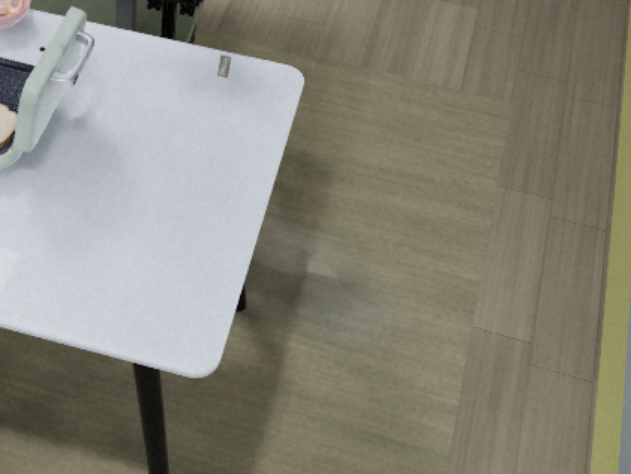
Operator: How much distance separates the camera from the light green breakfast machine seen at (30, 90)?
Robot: 6.2 ft.
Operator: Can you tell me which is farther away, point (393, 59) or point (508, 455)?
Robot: The more distant is point (393, 59).
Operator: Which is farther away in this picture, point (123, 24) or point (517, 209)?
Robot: Looks like point (517, 209).
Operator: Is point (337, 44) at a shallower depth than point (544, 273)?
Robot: Nope
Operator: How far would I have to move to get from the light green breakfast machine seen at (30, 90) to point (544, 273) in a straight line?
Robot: ~5.4 ft
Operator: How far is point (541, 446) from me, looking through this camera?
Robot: Close to 9.0 ft.
